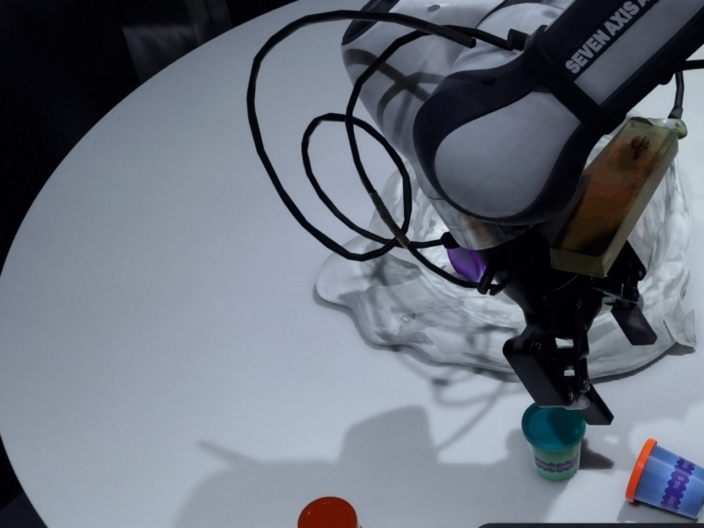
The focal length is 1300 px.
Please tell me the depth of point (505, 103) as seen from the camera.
0.700 m
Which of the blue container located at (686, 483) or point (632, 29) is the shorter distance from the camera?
point (632, 29)
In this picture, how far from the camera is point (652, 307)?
1.141 m
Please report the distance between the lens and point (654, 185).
0.860 m
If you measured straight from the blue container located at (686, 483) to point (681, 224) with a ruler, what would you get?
0.274 m
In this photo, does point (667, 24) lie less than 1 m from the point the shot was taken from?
yep
